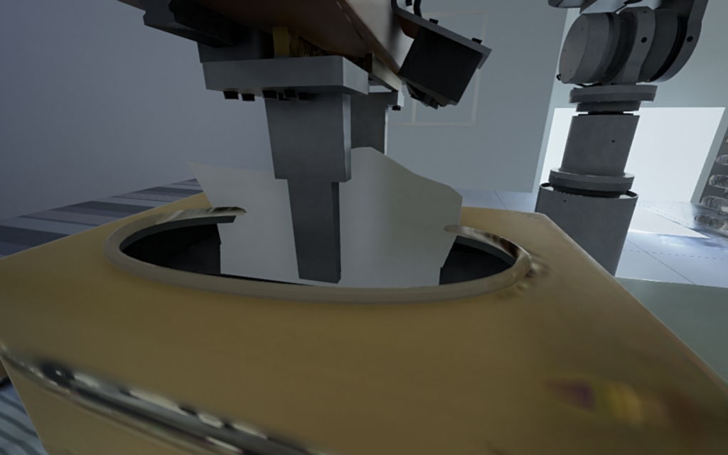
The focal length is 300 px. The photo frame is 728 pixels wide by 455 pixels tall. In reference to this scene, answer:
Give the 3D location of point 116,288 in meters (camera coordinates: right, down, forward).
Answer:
(-0.061, 0.015, 0.073)

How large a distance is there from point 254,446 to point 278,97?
0.09 m

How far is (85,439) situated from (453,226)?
137 millimetres

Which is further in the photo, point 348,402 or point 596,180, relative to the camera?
point 596,180

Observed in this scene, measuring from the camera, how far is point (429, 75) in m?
0.10

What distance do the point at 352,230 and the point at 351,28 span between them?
2.64 inches

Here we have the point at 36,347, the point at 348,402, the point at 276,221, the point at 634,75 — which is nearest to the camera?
the point at 348,402

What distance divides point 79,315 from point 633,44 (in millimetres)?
705

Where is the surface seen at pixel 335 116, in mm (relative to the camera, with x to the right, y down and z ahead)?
(-9, -33, 90)

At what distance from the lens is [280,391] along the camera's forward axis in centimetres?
6.2

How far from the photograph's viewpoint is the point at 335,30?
7.6 centimetres

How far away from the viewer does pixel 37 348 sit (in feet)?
0.27

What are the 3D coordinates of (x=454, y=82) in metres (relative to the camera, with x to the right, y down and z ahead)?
(0.031, -0.050, 0.103)

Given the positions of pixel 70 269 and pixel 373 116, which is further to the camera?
pixel 373 116

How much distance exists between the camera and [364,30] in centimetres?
7.7

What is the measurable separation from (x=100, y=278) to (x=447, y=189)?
105 millimetres

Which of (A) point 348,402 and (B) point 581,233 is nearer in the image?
(A) point 348,402

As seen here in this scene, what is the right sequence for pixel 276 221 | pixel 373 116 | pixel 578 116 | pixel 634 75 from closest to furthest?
1. pixel 276 221
2. pixel 373 116
3. pixel 634 75
4. pixel 578 116

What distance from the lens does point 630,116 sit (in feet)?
1.67

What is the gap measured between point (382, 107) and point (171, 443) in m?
0.15

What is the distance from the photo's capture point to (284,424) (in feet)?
0.21

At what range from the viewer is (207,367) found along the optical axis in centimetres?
6.5

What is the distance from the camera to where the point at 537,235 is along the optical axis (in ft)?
0.37
